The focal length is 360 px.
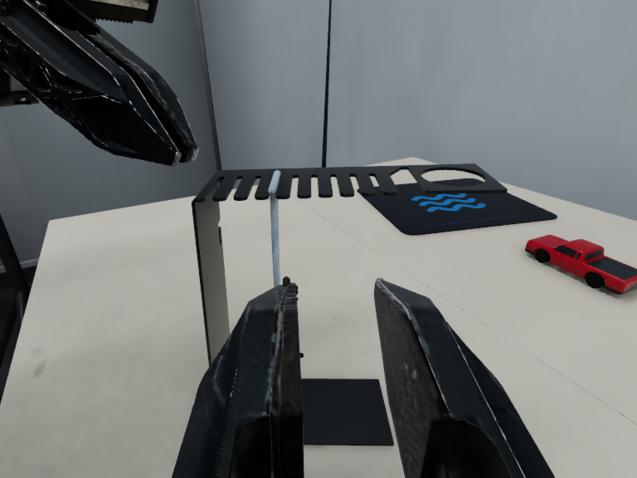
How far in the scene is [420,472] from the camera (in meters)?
0.060

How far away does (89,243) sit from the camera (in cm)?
48.9

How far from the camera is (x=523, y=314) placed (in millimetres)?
367

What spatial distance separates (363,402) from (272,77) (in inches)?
51.62

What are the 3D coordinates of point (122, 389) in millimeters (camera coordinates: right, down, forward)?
(-157, 120, 271)

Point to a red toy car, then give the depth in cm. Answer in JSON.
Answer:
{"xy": [593, 268], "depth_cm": 40.7}

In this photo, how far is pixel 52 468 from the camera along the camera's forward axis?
0.215 m

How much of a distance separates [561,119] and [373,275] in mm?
564

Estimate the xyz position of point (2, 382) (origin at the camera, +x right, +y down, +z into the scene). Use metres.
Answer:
(-1.126, 0.510, 1.178)

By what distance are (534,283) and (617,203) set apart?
41.0cm

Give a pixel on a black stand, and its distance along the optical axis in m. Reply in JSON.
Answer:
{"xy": [209, 289], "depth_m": 0.193}

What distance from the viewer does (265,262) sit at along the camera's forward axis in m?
0.448

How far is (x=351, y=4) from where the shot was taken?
110.3cm

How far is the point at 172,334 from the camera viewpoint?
0.328 metres

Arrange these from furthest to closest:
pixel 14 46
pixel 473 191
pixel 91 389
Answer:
pixel 91 389, pixel 473 191, pixel 14 46

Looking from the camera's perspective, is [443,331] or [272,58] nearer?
[443,331]

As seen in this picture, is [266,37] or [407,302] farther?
[266,37]

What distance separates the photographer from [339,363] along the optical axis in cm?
30.3
